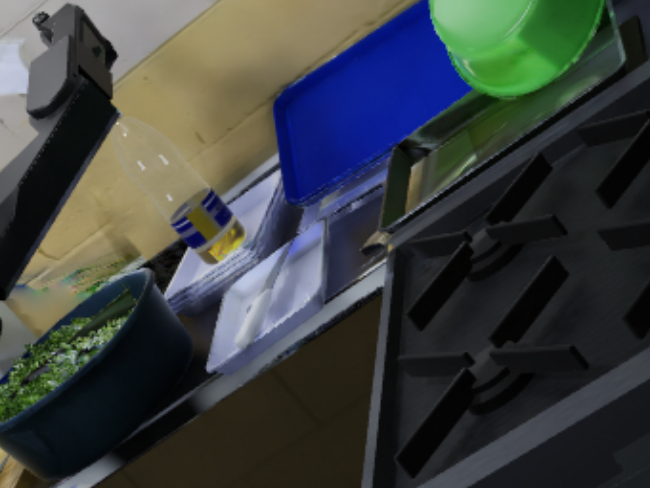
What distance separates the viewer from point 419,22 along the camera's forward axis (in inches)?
102.30

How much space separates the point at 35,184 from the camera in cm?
193.5

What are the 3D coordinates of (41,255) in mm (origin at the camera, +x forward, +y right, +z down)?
(2871, -562, 22)

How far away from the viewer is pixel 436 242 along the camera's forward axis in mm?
1874

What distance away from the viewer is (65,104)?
78.53 inches

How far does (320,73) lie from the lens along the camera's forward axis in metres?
2.673

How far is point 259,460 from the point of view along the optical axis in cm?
303.2

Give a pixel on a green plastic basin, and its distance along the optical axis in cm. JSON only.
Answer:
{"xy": [524, 12], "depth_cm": 211.1}

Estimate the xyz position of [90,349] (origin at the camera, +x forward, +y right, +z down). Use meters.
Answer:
(2.288, -0.368, 0.165)

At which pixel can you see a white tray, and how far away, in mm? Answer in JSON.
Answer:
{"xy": [249, 215], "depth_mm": 2693}

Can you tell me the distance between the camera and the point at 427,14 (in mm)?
2599

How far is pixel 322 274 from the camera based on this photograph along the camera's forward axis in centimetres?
214.0

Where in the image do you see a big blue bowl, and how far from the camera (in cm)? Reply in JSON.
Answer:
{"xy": [113, 416], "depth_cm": 221.9}

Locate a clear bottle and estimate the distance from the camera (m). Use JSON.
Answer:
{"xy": [178, 188], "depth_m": 2.511}
